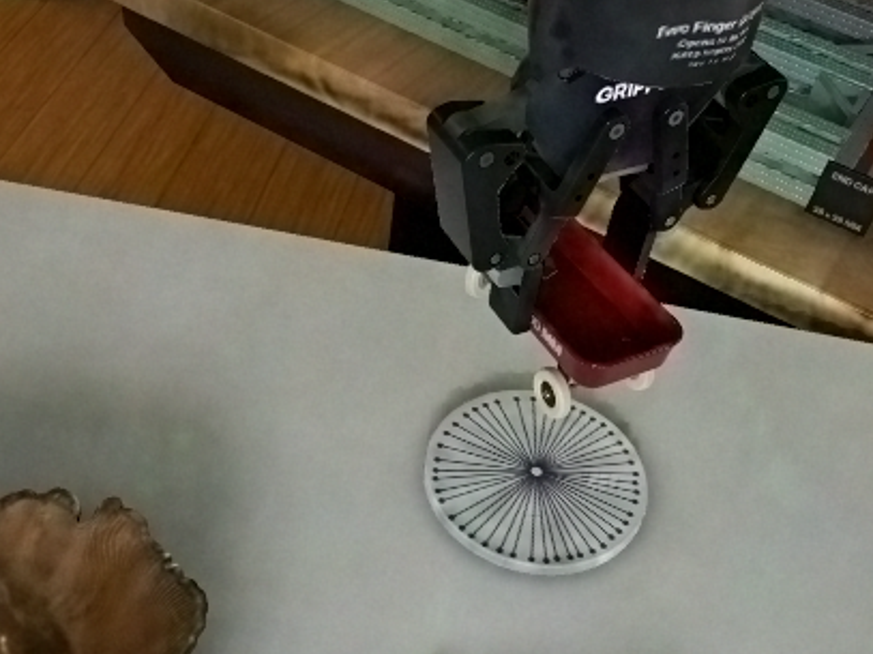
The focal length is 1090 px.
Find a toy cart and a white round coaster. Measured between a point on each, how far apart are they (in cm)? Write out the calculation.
Toy cart: pixel (586, 288), depth ≈ 46.1 cm
White round coaster: pixel (505, 483), depth ≈ 49.1 cm
Offset in the image plane ≈ 9.2 cm
Depth offset = 49.1 - 46.1 = 3.0 cm
Straight-line distance = √(offset in the image plane² + depth offset²) = √(9.2² + 3.0²) = 9.7 cm
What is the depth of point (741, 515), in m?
0.51
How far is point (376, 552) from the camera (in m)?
0.47
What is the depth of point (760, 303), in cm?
64.0
